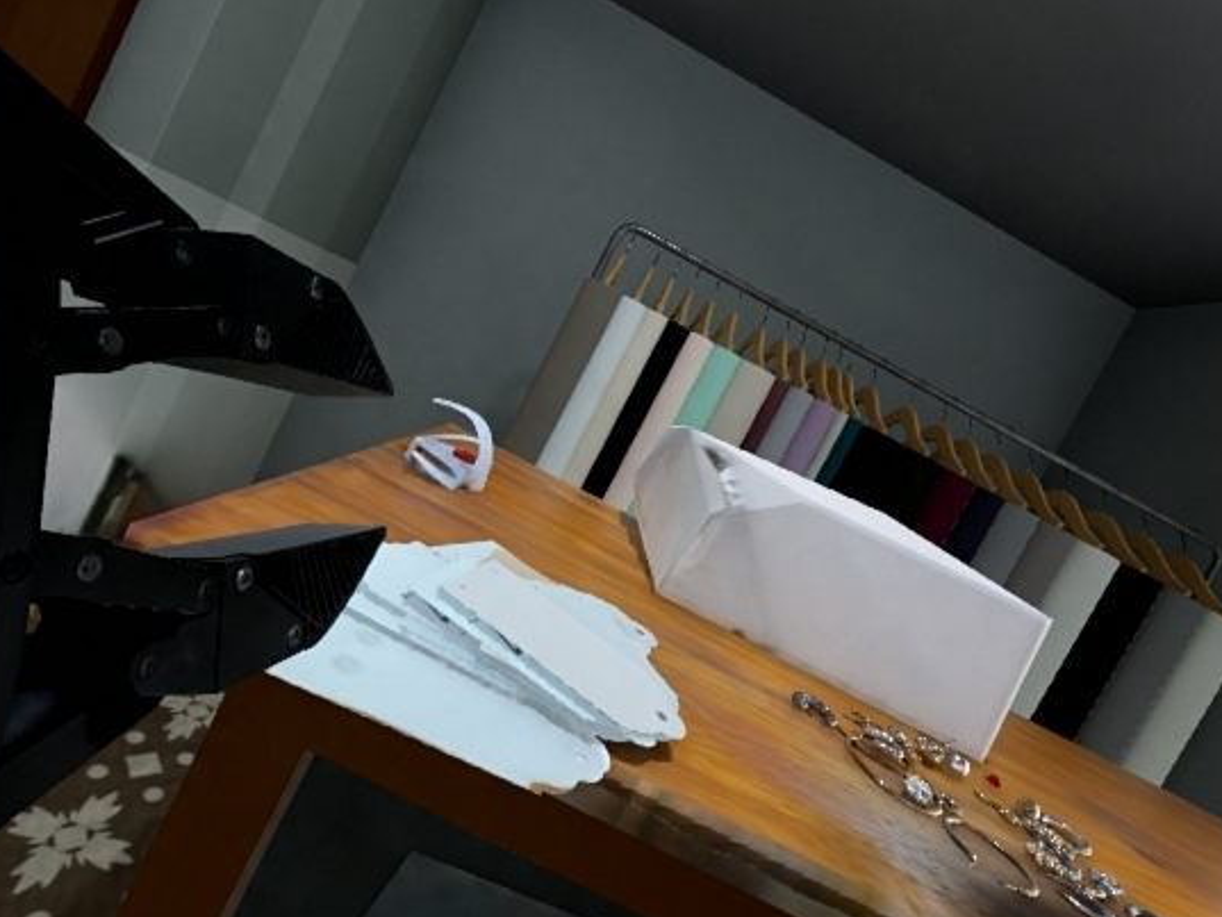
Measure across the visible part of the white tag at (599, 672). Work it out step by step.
True size: about 12.2 cm
Endpoints: (467, 571), (682, 736)
Size in the image = sqrt((682 - 467)^2 + (736 - 571)^2) = 271 px
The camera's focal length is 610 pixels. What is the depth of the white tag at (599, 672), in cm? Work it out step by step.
Distance = focal length * true size / size in the image = 610 * 12.2 / 271 = 27.5 cm
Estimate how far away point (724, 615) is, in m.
0.49
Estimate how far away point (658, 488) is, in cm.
62.6
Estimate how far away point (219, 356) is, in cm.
12.0
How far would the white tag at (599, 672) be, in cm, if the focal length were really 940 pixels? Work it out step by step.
Distance = focal length * true size / size in the image = 940 * 12.2 / 271 = 42.3 cm
